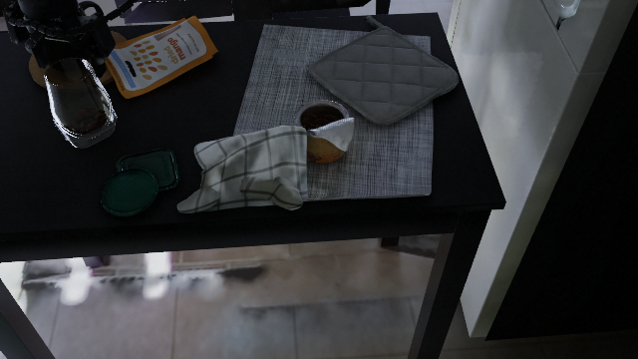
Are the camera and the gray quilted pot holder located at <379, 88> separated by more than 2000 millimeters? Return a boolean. false
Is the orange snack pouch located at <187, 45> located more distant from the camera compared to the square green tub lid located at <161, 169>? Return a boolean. true
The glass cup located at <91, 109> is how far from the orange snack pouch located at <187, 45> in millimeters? approximately 242 millimeters
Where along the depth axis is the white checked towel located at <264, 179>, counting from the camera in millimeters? approximately 908 millimeters
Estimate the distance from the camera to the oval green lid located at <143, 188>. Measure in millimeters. approximately 946 millimeters
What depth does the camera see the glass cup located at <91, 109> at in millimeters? approximately 964 millimeters
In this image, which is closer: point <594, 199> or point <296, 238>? point <296, 238>
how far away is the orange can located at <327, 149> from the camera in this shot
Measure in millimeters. approximately 967 millimeters
